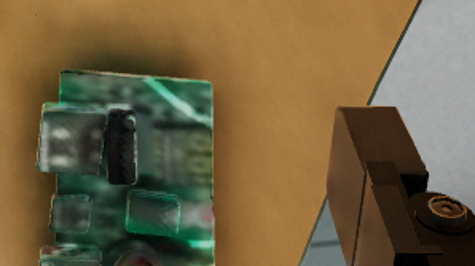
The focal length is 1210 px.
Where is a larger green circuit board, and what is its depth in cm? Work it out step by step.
Pixel: (104, 244)
Opposite edges: (55, 181), (213, 181)
Size in pixels = 213 - 55 = 158 px
Physical size ≈ 3.3 cm
Distance = focal length * physical size / size in pixels = 1210 * 3.3 / 158 = 25.3 cm
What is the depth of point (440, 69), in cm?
73.4
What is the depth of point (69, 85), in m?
0.247
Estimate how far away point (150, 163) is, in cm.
25.1
